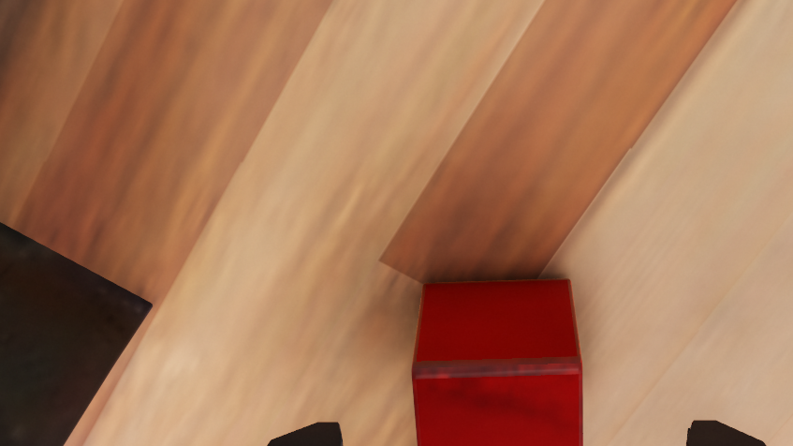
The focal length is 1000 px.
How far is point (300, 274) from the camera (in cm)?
19.1
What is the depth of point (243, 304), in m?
0.193
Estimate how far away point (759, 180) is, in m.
0.184
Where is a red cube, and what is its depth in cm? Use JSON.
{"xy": [477, 343], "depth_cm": 17.0}
